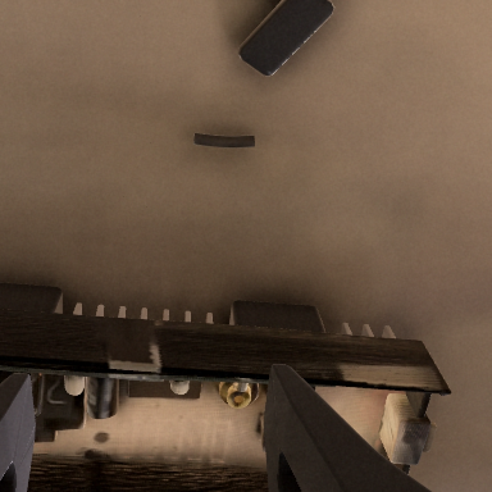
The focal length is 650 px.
Find the offset of the insulation scrap from the fingertip point, expressed in the gripper frame. Measure in cm.
Answer:
2 cm to the right, 2 cm up and 7 cm forward, relative to the hand.
Where does the black rectangular block sit relative to the end effector, in its frame, along all three axes? Measure in cm.
Answer:
You'd move 3 cm to the right, 5 cm up and 7 cm forward.
what's the forward distance to pixel (490, 9) from the fingertips along the gripper's axis
Measure in cm.
Answer:
About 8 cm along the axis.
Vertical misalignment, gripper frame, to pixel (490, 9): how much and which way? Measure in cm.
Answer:
Offset is 5 cm up.
